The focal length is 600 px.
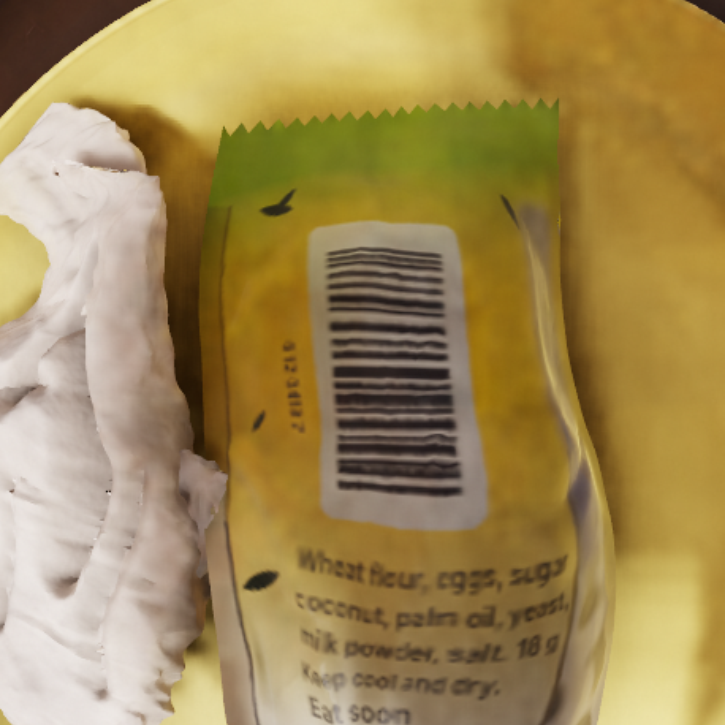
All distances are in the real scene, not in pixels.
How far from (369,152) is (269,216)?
0.01 metres

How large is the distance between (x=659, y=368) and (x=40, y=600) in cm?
9.9

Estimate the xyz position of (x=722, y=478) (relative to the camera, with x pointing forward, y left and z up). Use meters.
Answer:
(0.077, -0.054, -0.016)

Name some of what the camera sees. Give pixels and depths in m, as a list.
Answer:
- crumpled white tissue (56, 391): 0.077 m

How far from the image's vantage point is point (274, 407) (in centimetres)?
7.2

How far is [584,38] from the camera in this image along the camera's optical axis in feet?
0.26

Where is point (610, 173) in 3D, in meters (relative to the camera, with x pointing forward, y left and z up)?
(0.084, -0.037, 0.031)

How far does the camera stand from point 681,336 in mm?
80

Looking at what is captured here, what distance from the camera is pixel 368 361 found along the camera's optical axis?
6.4 cm

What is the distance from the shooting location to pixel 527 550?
2.30 inches

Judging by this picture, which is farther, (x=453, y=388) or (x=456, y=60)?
(x=456, y=60)

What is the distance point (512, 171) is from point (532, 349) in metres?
0.02

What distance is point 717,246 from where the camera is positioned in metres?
0.08

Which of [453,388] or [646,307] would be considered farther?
[646,307]

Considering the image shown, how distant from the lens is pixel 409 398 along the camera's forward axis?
0.205 feet

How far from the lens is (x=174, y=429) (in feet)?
0.26

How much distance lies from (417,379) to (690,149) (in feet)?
0.20
